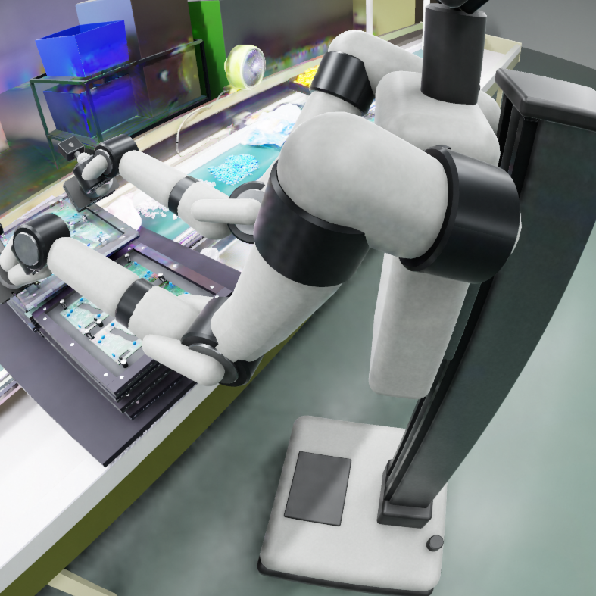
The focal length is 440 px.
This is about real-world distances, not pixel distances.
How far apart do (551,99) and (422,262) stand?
221 millimetres

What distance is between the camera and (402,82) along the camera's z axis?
1.395 feet

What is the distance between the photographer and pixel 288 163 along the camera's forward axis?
267mm

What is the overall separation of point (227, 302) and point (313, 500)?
33.32 inches

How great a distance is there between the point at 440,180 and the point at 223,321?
242 millimetres

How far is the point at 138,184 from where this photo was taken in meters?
0.647

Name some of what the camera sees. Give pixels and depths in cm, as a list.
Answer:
- green fan (238, 70): 151.7 cm

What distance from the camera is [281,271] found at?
315 mm

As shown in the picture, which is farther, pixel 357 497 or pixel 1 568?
pixel 357 497

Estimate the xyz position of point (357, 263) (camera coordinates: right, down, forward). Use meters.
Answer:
(0.044, -0.025, 0.320)

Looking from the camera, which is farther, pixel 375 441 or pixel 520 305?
pixel 375 441

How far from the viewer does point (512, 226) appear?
0.942 ft

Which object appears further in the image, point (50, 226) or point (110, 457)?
point (110, 457)

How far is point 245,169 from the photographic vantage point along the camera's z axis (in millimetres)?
1211

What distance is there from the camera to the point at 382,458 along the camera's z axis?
117.5cm

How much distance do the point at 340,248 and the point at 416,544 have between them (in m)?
1.005

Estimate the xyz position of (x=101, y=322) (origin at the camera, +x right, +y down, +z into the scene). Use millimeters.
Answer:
(-320, 42, 674)

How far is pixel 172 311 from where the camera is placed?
0.489 m
